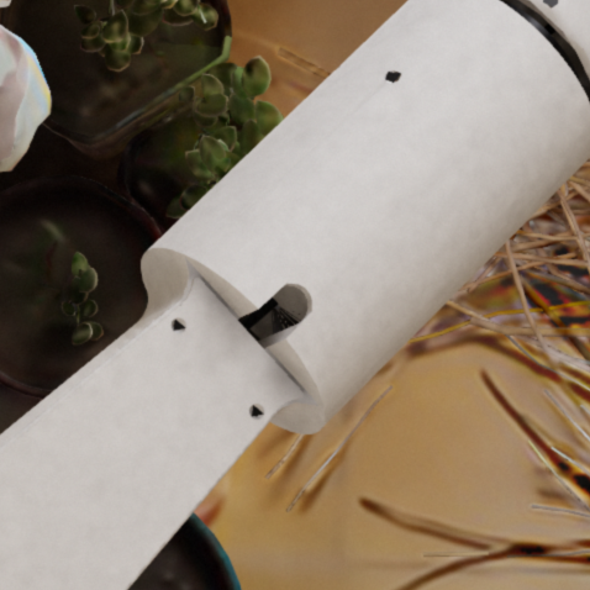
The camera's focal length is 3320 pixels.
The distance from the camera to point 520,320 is 164 cm.
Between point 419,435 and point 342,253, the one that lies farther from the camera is point 419,435.
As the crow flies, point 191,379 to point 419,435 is 79 cm.
